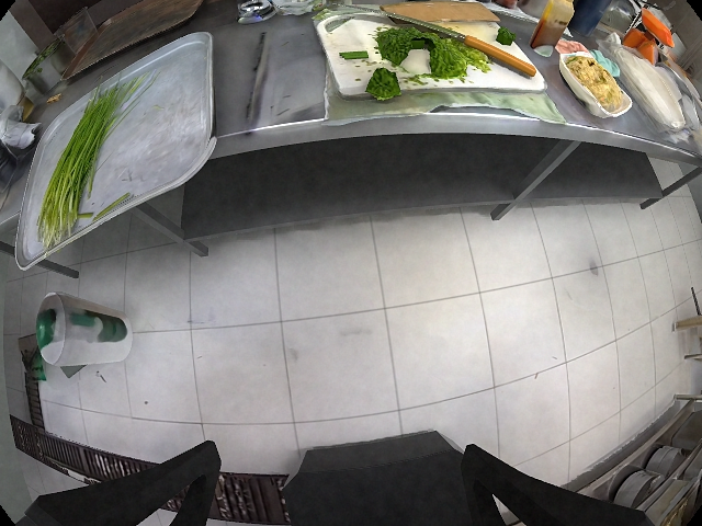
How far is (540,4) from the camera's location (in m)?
0.392

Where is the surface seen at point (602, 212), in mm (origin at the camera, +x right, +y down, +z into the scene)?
(1446, -293, 1234)

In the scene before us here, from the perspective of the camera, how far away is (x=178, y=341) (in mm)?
1069

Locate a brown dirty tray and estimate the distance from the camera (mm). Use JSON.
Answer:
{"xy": [146, 22], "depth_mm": 453}

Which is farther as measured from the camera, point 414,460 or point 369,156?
point 369,156

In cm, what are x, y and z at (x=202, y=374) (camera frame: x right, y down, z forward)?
(-60.8, 45.5, 103.6)

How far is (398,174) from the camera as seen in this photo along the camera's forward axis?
1.021 m

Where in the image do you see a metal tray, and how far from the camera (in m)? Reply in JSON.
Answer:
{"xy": [167, 152], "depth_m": 0.322}

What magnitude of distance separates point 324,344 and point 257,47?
965mm

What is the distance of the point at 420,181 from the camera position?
101.5 centimetres

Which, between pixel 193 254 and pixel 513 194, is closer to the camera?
pixel 513 194

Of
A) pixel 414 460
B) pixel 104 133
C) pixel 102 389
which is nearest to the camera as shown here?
pixel 104 133

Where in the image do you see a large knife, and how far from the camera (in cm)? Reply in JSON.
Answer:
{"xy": [520, 63], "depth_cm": 33.1}

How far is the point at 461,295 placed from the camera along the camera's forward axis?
1.122 meters

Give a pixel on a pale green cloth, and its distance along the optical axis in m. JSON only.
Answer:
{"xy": [408, 104], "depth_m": 0.335}

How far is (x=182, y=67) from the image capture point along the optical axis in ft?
1.227

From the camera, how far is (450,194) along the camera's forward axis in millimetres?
1002

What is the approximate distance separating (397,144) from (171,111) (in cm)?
87.5

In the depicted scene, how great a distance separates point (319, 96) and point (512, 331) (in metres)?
1.147

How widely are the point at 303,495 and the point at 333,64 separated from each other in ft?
3.491

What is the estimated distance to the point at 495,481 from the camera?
0.067 meters
